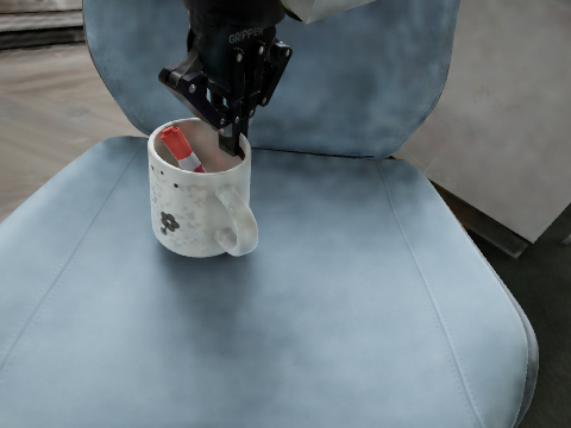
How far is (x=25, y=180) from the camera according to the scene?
4.221 feet

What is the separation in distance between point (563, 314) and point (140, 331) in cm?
133.6

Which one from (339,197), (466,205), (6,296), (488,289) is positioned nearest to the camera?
(6,296)

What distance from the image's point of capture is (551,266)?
122.4 cm

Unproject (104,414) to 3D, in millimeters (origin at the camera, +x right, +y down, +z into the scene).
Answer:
(-129, 144, 251)

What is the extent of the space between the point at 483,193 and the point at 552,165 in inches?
9.49

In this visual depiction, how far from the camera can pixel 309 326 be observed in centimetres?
31.3

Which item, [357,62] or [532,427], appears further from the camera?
[532,427]

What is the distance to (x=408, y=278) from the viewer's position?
0.350 meters

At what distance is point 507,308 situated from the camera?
287 millimetres

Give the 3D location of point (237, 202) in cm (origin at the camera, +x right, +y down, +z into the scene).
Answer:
(-3.8, -0.9, 27.6)

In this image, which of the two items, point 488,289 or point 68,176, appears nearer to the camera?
point 488,289

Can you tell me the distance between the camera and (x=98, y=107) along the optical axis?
1.698 metres

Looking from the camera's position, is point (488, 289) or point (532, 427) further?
point (532, 427)

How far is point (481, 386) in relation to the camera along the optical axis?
26.9 centimetres

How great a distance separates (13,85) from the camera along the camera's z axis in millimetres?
1764

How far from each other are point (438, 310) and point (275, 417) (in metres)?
0.178

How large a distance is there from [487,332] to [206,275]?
26.6cm

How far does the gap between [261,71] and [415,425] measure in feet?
1.031

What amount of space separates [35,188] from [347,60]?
1.262 meters

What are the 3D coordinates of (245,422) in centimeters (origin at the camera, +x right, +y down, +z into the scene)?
(-2.9, 15.7, 25.7)

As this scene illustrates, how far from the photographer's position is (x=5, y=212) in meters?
1.169

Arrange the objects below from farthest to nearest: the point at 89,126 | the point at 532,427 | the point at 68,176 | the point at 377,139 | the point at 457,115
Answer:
the point at 89,126 → the point at 457,115 → the point at 532,427 → the point at 377,139 → the point at 68,176
